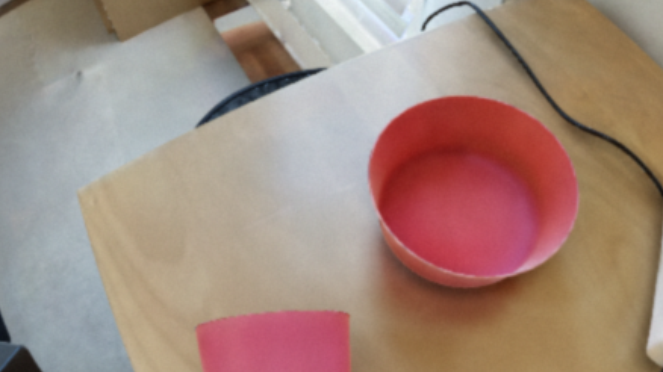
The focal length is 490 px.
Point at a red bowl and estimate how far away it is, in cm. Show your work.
Location: (477, 201)
Endpoints: (378, 219), (567, 153)
Span in the image = √((567 - 378)² + (219 - 153)²) = 200 px
Real span ≈ 12.1 cm
Depth = focal length · real span / span in the image = 490 · 12.1 / 200 = 29.6 cm
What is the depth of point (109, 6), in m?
1.342
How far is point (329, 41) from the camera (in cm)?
113.6
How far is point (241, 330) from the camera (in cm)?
19.7
